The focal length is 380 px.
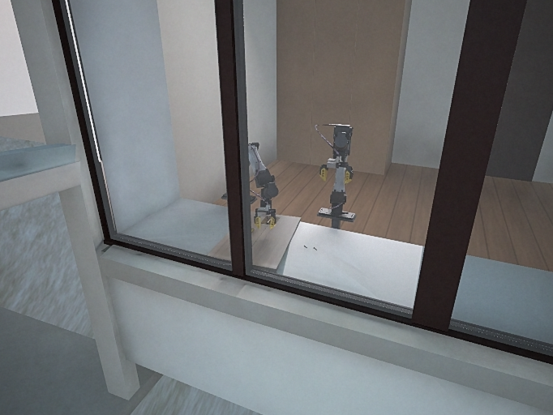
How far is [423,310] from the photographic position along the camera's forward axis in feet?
4.307

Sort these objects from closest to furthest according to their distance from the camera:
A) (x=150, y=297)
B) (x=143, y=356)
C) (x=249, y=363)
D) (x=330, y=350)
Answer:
1. (x=330, y=350)
2. (x=249, y=363)
3. (x=150, y=297)
4. (x=143, y=356)

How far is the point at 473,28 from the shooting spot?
93.9 centimetres

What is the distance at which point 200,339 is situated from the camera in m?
1.838

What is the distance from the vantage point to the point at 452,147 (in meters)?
1.068

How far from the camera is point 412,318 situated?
1345 mm

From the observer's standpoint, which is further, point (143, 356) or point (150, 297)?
point (143, 356)

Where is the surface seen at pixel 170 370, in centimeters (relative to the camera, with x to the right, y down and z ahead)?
(-55.6, 86.2, 205.2)

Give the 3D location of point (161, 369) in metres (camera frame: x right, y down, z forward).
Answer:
(-0.612, 0.865, 2.081)

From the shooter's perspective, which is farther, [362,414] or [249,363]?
[249,363]

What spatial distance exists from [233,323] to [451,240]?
3.219 ft

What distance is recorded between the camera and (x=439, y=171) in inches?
43.65

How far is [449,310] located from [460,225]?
31.9 centimetres

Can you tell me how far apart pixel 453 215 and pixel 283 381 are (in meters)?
1.067

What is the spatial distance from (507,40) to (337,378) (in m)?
1.316

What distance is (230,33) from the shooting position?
121.2 centimetres

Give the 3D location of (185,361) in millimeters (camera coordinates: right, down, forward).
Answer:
(-460, 781, 1964)

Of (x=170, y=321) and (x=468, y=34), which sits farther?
(x=170, y=321)

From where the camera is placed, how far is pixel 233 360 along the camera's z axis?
5.904ft

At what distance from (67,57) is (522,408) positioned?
6.868 feet

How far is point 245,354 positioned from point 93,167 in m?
1.083

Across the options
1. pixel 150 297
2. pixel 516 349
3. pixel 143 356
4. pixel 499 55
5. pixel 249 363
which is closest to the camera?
pixel 499 55

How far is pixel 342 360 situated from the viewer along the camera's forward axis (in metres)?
1.514
